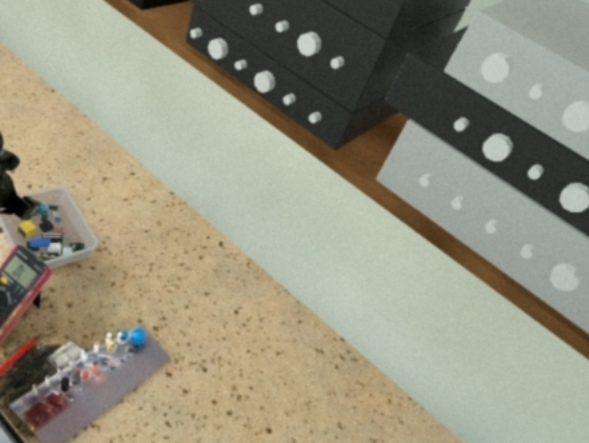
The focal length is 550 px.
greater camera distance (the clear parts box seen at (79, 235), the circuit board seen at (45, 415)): clear parts box
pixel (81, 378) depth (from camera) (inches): 39.3
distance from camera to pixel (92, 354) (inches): 40.8
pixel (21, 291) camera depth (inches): 39.1
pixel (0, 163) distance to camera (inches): 35.1
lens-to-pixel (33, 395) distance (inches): 37.4
